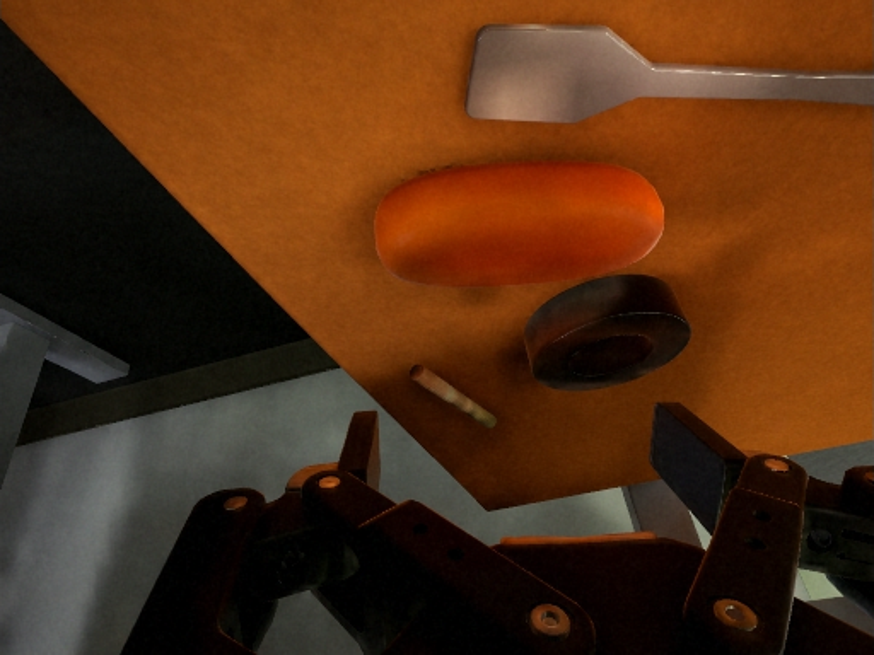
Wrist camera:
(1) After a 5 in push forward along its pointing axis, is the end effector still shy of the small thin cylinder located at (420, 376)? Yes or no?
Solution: No
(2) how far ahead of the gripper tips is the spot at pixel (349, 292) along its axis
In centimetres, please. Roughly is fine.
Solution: 3 cm
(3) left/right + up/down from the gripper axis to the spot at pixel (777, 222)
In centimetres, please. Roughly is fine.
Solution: Right 10 cm, then up 6 cm
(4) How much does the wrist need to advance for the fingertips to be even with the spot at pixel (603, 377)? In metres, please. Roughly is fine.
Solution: 0.06 m
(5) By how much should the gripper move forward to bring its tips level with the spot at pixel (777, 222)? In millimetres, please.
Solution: 26 mm
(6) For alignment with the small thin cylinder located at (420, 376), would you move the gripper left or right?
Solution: Left
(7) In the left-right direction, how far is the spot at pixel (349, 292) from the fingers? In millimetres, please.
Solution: Left 55 mm
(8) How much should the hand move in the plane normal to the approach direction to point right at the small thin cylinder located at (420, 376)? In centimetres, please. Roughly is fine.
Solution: Left 3 cm, then down 1 cm
